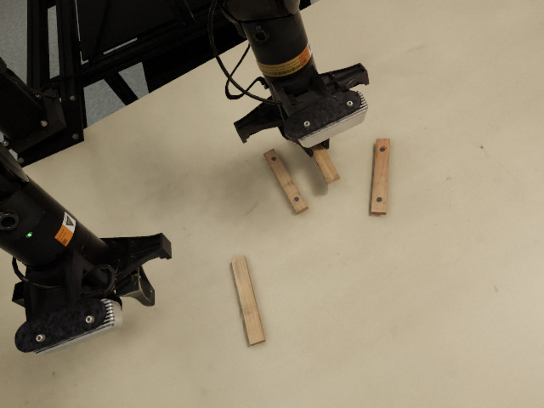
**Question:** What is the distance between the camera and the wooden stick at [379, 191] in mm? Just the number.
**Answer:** 540

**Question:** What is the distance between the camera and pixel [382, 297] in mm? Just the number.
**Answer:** 486

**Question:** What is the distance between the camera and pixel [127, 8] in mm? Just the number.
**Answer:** 926

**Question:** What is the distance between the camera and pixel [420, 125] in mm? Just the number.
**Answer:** 578

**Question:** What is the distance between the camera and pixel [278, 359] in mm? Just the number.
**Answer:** 484

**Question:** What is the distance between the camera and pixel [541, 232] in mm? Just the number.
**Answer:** 475

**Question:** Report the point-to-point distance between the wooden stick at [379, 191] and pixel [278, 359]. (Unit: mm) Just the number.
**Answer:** 233

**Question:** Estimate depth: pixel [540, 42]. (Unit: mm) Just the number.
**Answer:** 591

